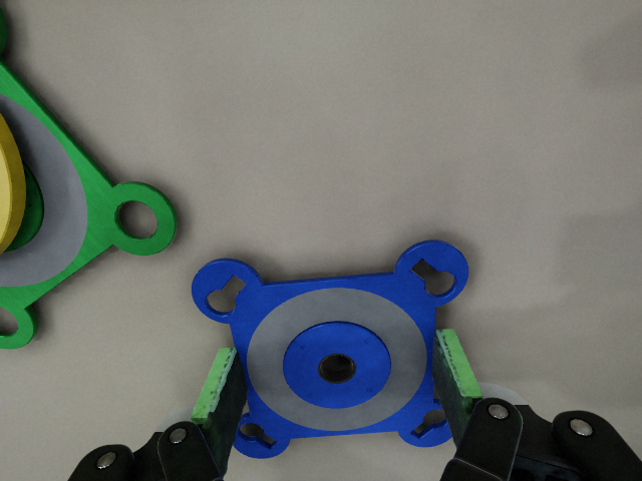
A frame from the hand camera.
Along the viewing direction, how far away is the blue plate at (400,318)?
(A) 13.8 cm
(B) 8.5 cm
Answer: A
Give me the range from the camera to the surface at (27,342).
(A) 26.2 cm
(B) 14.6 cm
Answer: B
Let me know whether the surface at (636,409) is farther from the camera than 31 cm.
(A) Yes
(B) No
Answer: B
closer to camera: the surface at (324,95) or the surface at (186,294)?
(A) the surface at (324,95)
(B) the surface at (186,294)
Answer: A
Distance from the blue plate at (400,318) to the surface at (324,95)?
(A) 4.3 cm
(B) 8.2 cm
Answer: B
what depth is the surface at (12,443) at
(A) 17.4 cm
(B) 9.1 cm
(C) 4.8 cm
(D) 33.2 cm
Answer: A
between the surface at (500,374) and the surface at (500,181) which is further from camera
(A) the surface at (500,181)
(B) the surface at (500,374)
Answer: B
